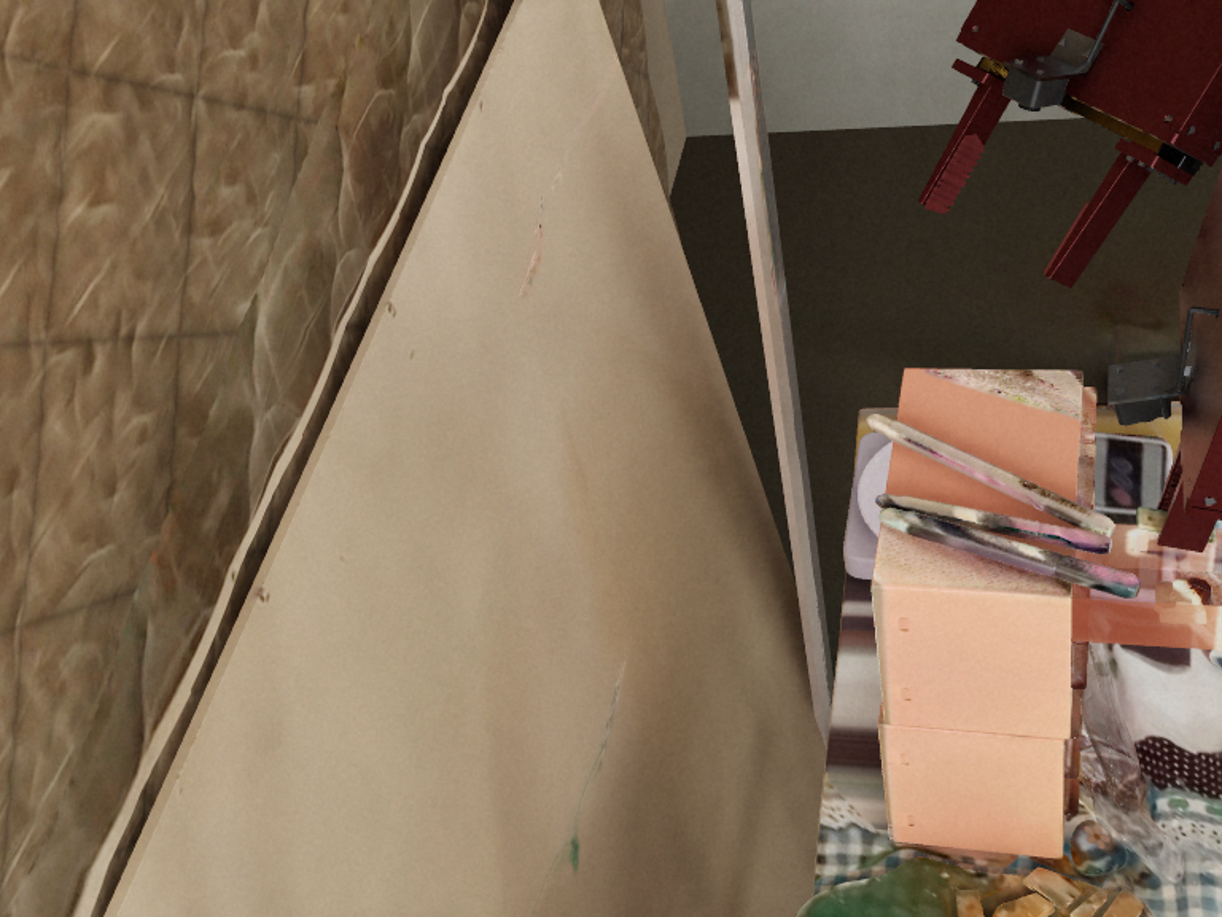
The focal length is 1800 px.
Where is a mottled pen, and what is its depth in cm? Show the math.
Position in the image: (1124, 589)
Opposite edges: (878, 514), (1139, 589)
Size in pixels = sqrt((1139 - 878)^2 + (589 - 514)^2) = 272 px
Physical size ≈ 14.0 cm
Distance from the camera = focal length * physical size / size in pixels = 1800 * 14.0 / 272 = 92.6 cm
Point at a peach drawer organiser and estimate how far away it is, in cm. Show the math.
Position in the image: (985, 785)
Opposite edges: (883, 774), (1079, 774)
Size in pixels = 1079 - 883 = 196 px
Physical size ≈ 11.0 cm
Distance from the camera = focal length * physical size / size in pixels = 1800 * 11.0 / 196 = 101.0 cm
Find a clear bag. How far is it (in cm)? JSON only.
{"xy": [1106, 723], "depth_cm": 110.9}
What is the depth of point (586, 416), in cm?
137.4
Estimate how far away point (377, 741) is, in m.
1.035
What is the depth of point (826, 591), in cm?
223.1
